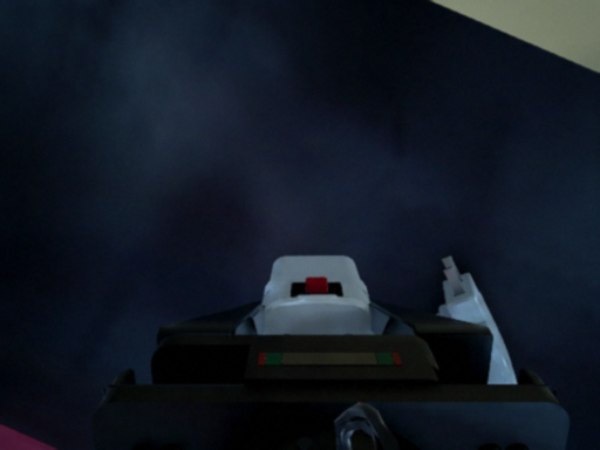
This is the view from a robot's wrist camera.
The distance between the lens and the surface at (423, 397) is 105 mm.
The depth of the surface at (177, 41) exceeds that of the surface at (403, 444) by 156 mm.
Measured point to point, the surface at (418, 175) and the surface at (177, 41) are 146 mm apart.
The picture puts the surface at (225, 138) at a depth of 276 mm.
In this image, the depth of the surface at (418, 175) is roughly 266 mm.
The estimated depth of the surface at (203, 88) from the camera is 267 mm.
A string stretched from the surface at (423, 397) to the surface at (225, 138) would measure 203 mm.
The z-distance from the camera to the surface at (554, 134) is 247 mm.
